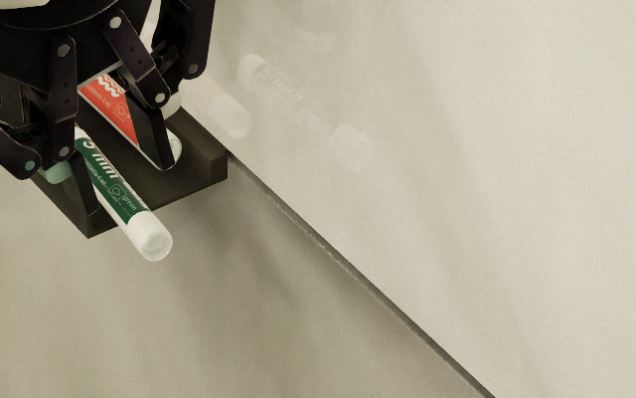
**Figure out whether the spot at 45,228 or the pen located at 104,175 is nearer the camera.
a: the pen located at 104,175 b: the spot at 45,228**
a

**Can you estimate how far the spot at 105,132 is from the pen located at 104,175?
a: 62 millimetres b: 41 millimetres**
a

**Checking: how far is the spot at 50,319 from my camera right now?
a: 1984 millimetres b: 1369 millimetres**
b

